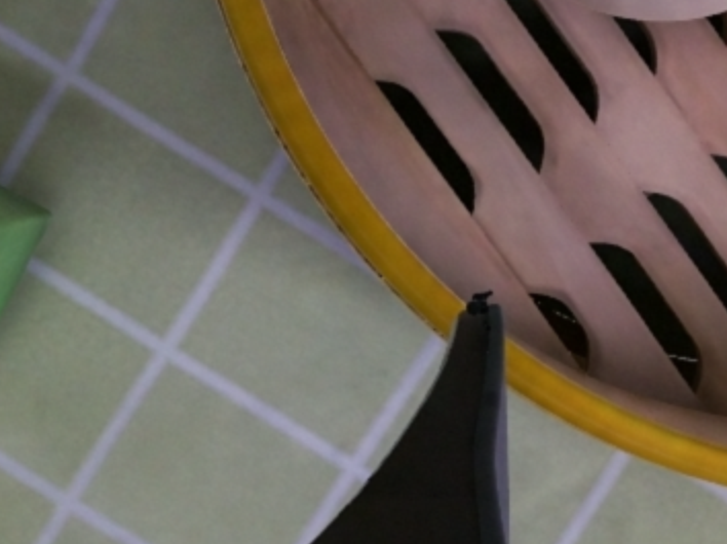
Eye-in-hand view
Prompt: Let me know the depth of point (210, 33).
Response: I'd say 8.4 inches.

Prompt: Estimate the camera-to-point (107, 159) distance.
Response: I'd estimate 8.7 inches.

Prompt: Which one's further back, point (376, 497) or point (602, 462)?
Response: Point (602, 462) is farther.

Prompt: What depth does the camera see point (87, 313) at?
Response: 8.8 inches or so.

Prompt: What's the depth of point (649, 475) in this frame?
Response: Its depth is about 8.6 inches.

